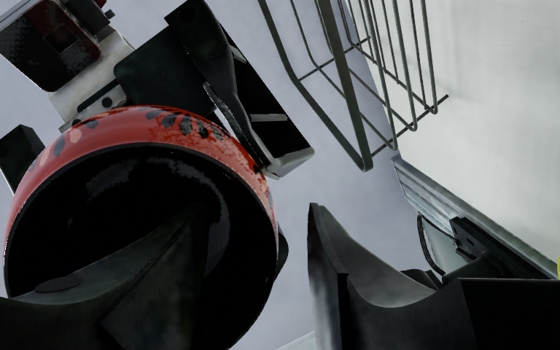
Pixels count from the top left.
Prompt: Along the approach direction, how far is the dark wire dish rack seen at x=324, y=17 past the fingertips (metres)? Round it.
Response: 0.21 metres

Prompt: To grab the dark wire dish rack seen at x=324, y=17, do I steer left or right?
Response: right

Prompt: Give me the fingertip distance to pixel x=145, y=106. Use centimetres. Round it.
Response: 5 centimetres

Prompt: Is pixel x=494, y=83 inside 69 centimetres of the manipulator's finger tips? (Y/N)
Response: Y

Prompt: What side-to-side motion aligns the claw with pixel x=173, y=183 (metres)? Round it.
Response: 0.03 metres to the left

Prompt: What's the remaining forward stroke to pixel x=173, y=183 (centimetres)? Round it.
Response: 2 centimetres

